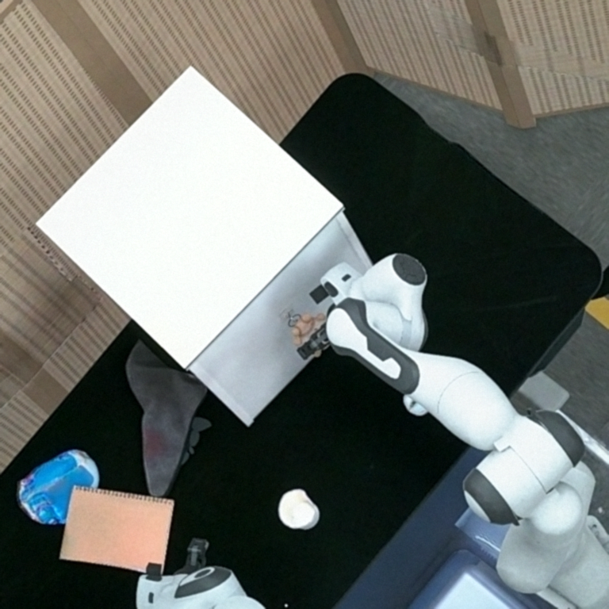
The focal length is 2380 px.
Am I right that the white round container is wider than 0.1 ft?
Yep.
What depth would a depth sensor at the camera report for the tan spiral notebook? A rough figure will do.
16 ft.
